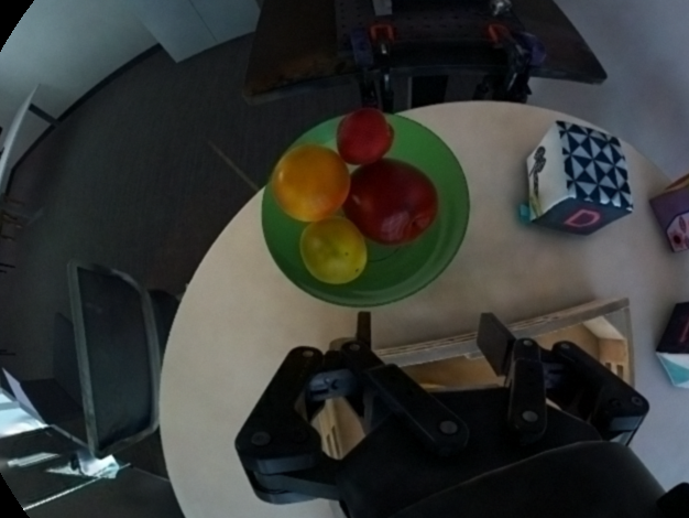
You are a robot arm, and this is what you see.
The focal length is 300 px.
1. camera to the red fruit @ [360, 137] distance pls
Approximately 0.196 metres.
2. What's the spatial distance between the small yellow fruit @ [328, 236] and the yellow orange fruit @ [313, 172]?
Around 0.047 metres, point to point.
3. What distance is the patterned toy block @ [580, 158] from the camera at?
Approximately 0.180 metres.
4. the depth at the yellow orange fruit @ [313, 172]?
Roughly 0.194 metres from the viewpoint.
